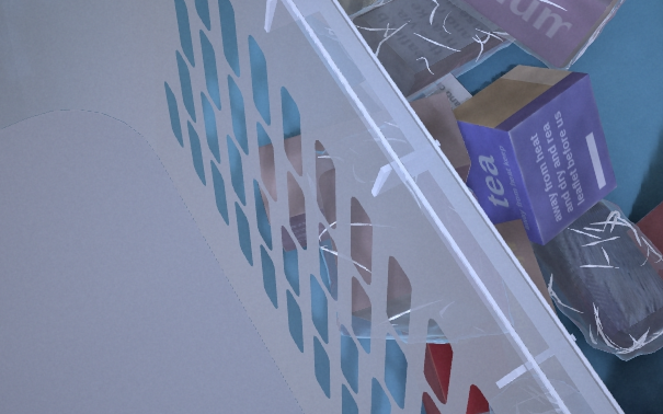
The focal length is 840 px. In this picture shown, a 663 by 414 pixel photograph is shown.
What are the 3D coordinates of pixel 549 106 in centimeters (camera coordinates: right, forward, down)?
(6.5, 25.2, -3.0)

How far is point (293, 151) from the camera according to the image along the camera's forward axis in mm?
246

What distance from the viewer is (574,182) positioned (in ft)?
0.87

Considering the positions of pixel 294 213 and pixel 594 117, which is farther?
pixel 594 117

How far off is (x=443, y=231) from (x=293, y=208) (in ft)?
0.33

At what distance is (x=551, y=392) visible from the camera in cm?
13.7

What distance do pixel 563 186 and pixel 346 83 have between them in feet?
0.42

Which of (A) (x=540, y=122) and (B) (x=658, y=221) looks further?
(B) (x=658, y=221)

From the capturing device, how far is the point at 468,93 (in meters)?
0.30

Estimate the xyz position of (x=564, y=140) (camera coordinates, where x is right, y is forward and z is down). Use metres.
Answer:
(0.072, 0.259, -0.020)

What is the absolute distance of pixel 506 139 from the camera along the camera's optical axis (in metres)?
0.25

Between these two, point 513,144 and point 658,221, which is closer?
point 513,144

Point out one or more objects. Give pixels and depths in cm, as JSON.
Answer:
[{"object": "white plastic basket", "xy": [75, 303], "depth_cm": 26.0}]

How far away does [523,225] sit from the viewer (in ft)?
0.87

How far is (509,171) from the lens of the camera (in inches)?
10.12

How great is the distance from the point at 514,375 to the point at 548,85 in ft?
0.46

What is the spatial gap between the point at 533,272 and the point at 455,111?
57 mm

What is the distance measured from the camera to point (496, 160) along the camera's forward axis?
10.20 inches
